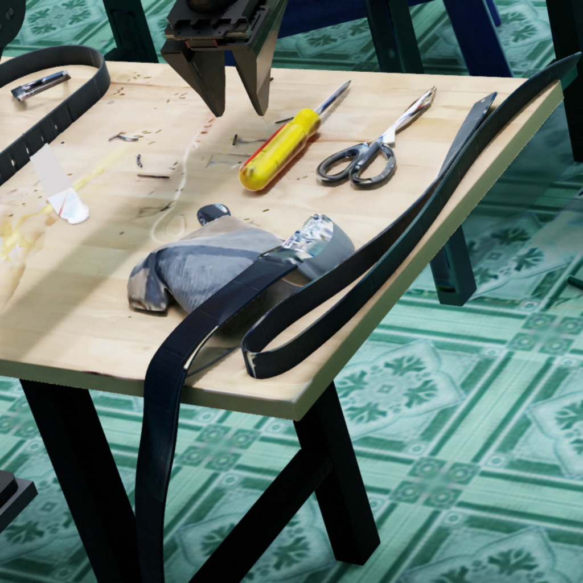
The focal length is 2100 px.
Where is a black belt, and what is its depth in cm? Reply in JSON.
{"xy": [293, 266], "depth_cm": 164.3}
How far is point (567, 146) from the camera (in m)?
2.871
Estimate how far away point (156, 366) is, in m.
1.592
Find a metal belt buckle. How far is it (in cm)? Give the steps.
Location: (17, 91)
Edge pixels: (14, 96), (67, 72)
Apparent size = √((67 - 14)² + (96 - 72)²) = 58 px
Real size ≈ 5.8 cm
Distance from the camera = focal length × real size / apparent size = 2100 × 5.8 / 58 = 210.0 cm
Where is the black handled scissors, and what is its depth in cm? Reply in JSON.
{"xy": [364, 148], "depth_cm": 181.9}
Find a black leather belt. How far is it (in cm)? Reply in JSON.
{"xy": [13, 73], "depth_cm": 214.8}
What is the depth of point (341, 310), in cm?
160.0
